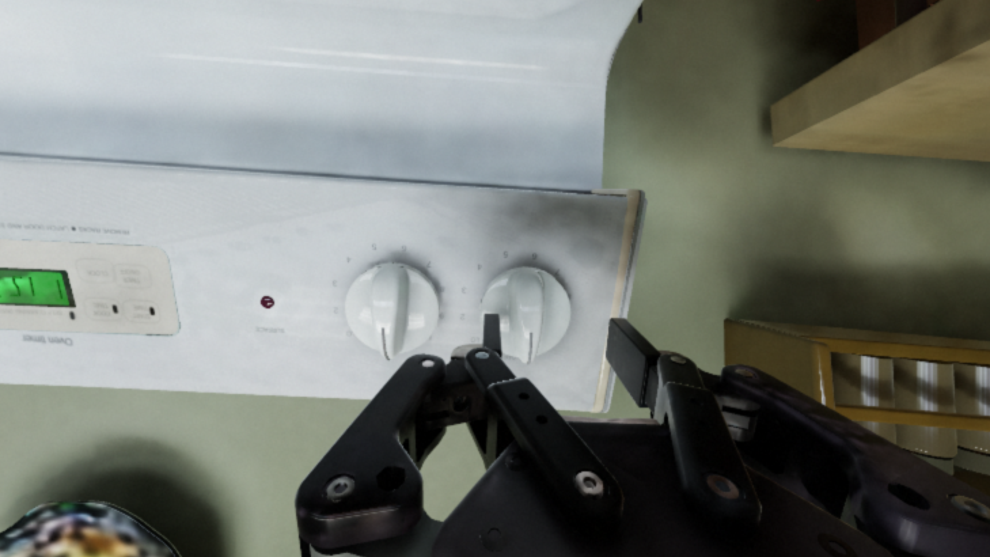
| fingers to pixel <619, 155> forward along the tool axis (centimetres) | 23.6 |
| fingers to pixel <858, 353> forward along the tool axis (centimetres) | 10.8 |
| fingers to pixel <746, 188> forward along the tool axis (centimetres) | 23.0 |
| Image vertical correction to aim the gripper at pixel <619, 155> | up |
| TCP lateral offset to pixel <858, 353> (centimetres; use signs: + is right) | 27.8 |
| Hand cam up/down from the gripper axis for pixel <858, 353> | down |
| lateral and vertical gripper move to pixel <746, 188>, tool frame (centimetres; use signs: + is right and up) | 25.4, 6.1 |
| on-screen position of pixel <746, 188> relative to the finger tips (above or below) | above |
